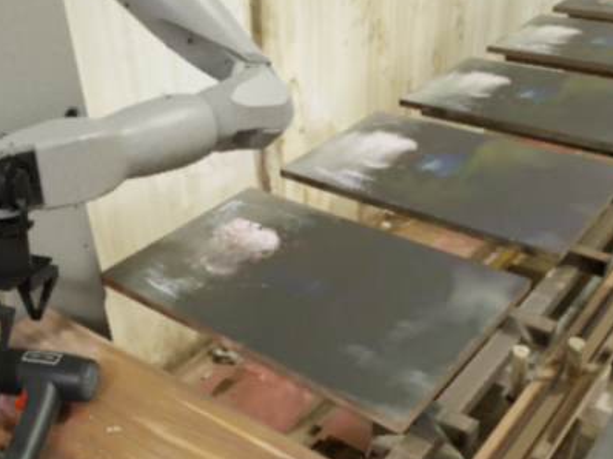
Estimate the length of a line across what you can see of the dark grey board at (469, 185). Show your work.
Physical size: about 62.2 cm
Edge pixels: (311, 150), (598, 215)
Size in the image = sqrt((598 - 311)^2 + (215 - 150)^2) = 294 px
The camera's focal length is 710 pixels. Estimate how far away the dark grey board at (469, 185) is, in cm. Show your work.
Depth = focal length * physical size / size in the image = 710 * 62.2 / 294 = 150.2 cm
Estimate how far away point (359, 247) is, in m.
1.287
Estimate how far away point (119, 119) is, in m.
0.960
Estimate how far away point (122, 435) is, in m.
0.945
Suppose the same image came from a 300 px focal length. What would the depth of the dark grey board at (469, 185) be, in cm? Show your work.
Depth = focal length * physical size / size in the image = 300 * 62.2 / 294 = 63.5 cm
